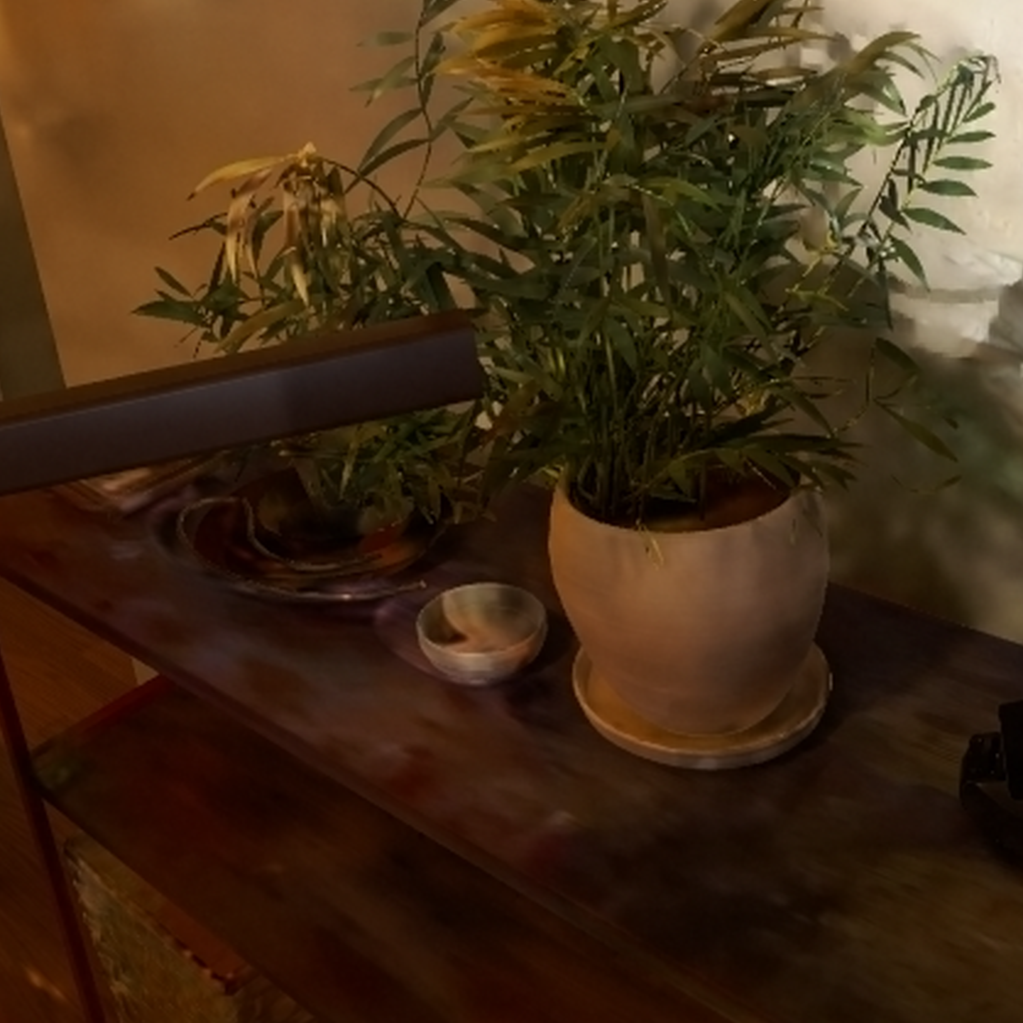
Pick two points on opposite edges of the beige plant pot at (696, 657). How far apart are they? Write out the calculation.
Actual size: about 15.2 cm
Opposite edges: (558, 593), (819, 621)
Size in the image = sqrt((819 - 558)^2 + (621 - 593)^2) = 262 px
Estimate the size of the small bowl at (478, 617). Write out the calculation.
Actual size: about 9.2 cm
Opposite edges: (418, 631), (545, 631)
Size in the image = 545 - 418 = 127 px
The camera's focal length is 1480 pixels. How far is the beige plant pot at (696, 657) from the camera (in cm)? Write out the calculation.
Depth = focal length * actual size / size in the image = 1480 * 15.2 / 262 = 85.9 cm
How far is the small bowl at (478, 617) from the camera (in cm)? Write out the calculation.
Depth = focal length * actual size / size in the image = 1480 * 9.2 / 127 = 107.2 cm
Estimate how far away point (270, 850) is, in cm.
133.7
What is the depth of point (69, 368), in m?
1.869
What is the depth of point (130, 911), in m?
1.402
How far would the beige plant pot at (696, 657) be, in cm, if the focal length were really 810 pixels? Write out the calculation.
Depth = focal length * actual size / size in the image = 810 * 15.2 / 262 = 47.0 cm
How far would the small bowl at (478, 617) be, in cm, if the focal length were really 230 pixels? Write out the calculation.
Depth = focal length * actual size / size in the image = 230 * 9.2 / 127 = 16.7 cm
